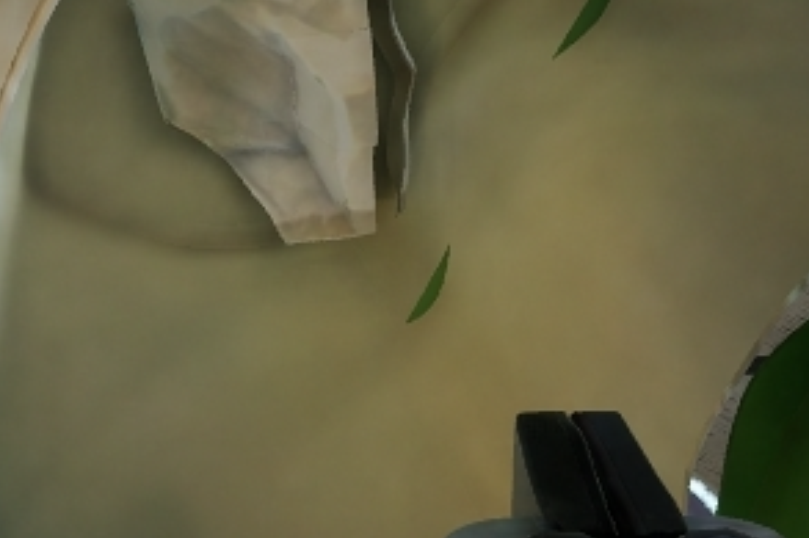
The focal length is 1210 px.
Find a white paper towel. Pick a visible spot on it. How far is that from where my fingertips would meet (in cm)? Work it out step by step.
Where the fingertips would meet: at (563, 474), depth: about 16.7 cm
White paper towel: at (244, 15), depth: about 39.5 cm
Forward = object depth - fingertip depth = 39.5 - 16.7 = 22.8 cm
Right of the fingertips: about -7.1 cm
Down from the fingertips: about -10.0 cm
Total distance = sqrt(forward^2 + right^2 + down^2) = sqrt(22.8^2 + (-7.1)^2 + (-10.0)^2) = 25.9 cm
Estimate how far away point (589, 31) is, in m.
0.400
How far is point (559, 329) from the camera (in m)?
0.349
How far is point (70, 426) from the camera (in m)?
0.341
